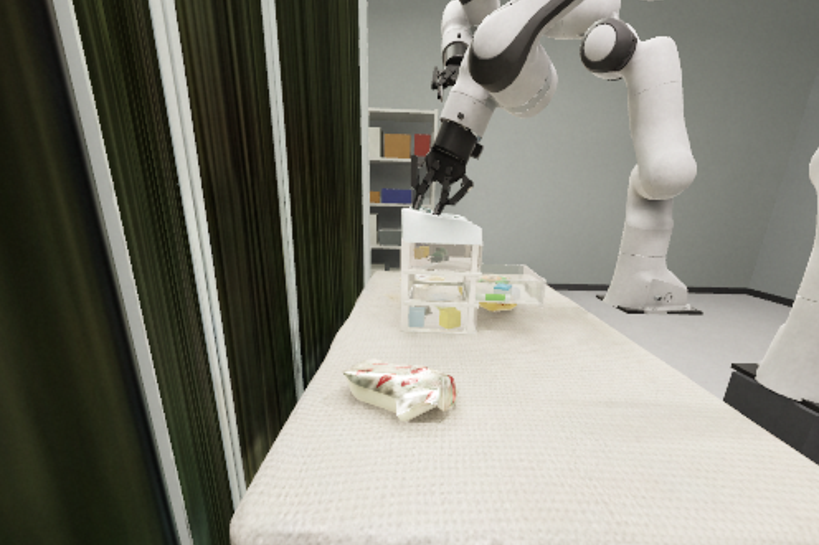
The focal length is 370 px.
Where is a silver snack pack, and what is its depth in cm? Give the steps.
Location: (410, 388)
Endpoints: (348, 383), (457, 399)
Apparent span = √((457 - 348)² + (399 - 383)²) = 110 px
True span ≈ 14.5 cm
Distance = focal length × true span / apparent span = 370 × 14.5 / 110 = 48.8 cm
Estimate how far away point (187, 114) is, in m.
0.722
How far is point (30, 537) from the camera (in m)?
0.240
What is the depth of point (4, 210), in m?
0.216
